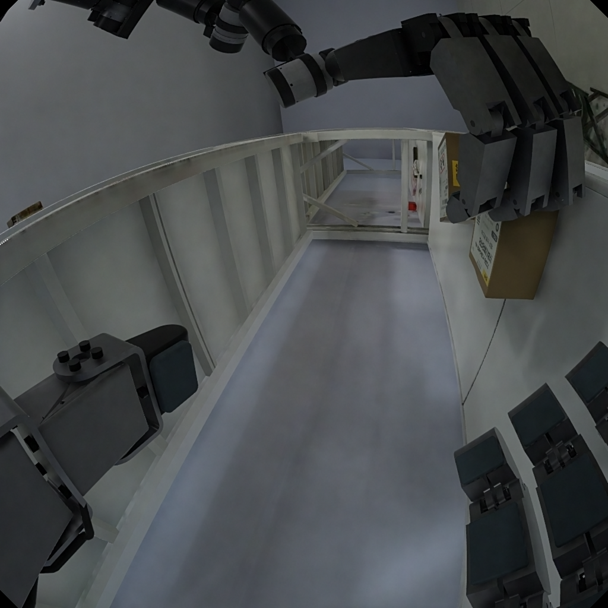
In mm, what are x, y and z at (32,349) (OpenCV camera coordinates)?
(-281, 47, 202)

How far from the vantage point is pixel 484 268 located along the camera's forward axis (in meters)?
0.237

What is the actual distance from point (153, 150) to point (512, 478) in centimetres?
198.2

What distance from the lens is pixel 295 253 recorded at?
2.981ft

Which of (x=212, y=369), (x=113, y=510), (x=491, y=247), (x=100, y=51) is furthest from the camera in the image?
(x=100, y=51)

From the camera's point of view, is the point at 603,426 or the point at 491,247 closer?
the point at 603,426

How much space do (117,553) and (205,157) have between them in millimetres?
608

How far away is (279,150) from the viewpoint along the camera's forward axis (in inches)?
29.35

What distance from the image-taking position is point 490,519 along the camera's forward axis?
7.3cm

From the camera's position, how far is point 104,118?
3.368 feet

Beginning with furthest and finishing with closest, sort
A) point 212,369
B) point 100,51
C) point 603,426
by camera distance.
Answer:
point 100,51, point 212,369, point 603,426

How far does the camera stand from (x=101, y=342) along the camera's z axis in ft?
0.240

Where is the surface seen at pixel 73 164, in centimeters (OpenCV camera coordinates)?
(-109.2, -66.1, 94.3)

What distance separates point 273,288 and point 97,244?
49.2cm

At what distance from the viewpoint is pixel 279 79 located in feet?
0.997

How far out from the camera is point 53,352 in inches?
8.98

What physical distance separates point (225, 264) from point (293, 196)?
502mm

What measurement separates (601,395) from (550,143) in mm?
138

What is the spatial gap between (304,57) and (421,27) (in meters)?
0.285

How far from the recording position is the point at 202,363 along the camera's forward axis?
512 millimetres

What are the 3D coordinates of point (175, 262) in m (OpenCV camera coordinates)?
(-0.193, -0.062, 0.400)

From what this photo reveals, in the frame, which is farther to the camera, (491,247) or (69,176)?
(69,176)

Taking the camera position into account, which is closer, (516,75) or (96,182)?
(516,75)
